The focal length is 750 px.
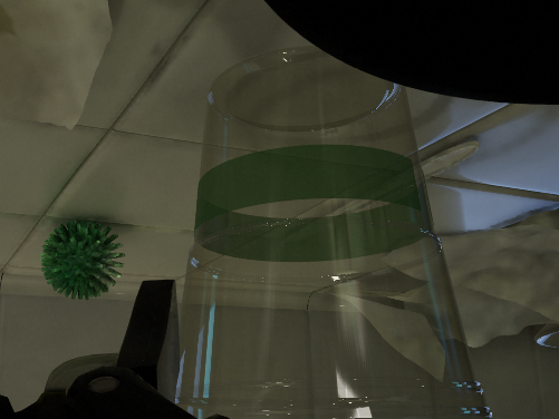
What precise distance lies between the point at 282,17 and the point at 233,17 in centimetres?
12.1

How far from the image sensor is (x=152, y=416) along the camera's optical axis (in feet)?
0.338

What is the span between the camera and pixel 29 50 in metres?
0.166

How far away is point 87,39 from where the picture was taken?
0.492ft

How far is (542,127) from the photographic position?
260 millimetres

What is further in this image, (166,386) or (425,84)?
(166,386)

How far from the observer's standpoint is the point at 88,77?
160mm

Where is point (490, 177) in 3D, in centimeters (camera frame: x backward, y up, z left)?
(-31.0, 1.3, -8.5)

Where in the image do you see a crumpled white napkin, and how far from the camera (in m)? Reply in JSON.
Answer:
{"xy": [532, 275], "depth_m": 0.430}

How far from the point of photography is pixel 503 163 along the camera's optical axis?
0.963 ft

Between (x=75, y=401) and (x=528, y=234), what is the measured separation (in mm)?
311

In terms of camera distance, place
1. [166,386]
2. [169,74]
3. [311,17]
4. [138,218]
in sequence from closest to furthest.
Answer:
[311,17], [166,386], [169,74], [138,218]

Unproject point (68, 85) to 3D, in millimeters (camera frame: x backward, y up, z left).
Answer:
(-173, 29, 49)

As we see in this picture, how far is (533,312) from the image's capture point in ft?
1.653

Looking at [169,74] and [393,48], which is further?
[169,74]

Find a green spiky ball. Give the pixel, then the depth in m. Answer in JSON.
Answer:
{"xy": [89, 259], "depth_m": 0.335}

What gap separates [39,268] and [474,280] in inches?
10.31

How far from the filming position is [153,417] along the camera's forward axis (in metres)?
0.103

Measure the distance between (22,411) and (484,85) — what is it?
8.3 centimetres
